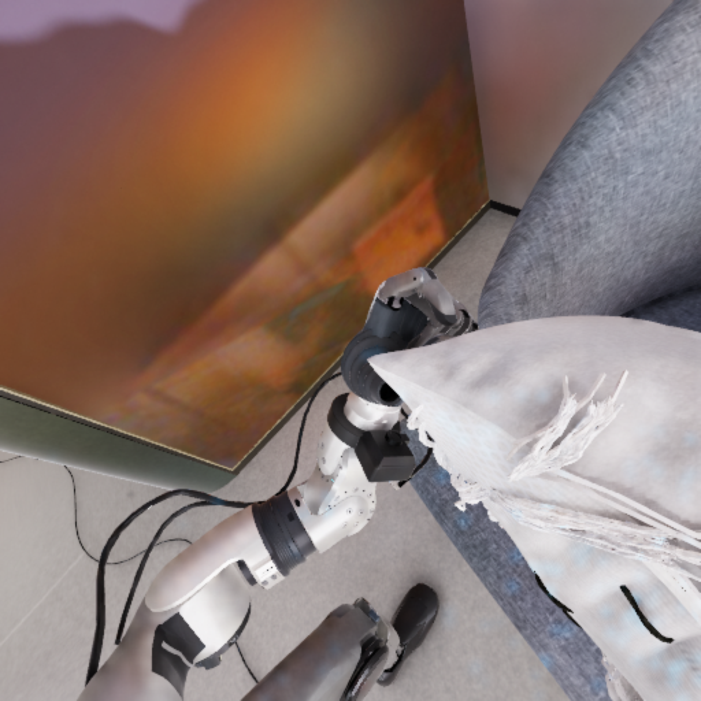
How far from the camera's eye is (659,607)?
0.437ft

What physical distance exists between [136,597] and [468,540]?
3.593 feet

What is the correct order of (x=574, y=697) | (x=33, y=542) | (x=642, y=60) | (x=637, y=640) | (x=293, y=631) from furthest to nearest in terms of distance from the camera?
(x=33, y=542) > (x=293, y=631) > (x=574, y=697) > (x=642, y=60) > (x=637, y=640)

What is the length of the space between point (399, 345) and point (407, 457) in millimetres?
83

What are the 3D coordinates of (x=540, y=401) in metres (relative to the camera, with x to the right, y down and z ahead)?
(0.074, 0.020, 0.146)

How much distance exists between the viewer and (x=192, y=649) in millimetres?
271

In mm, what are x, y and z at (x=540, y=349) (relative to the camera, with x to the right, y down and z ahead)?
(78, 0, 154)

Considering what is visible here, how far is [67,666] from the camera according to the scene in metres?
1.062

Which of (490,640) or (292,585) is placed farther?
(292,585)

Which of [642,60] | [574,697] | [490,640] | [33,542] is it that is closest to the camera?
[642,60]

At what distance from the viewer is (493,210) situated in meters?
1.257

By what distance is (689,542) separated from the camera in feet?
0.388

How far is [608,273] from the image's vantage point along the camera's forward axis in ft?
1.436

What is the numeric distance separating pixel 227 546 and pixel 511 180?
3.908 feet

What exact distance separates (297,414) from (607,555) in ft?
3.509

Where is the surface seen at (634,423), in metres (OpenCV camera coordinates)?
(0.098, 0.025, 0.129)

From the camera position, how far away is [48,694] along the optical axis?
1.043 m

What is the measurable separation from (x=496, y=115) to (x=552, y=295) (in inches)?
31.09

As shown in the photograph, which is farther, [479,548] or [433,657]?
[433,657]

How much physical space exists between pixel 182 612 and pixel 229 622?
0.128 feet

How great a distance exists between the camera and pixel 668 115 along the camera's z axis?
0.336m

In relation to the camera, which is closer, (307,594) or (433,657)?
(433,657)

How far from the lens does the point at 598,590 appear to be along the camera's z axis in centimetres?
14.7
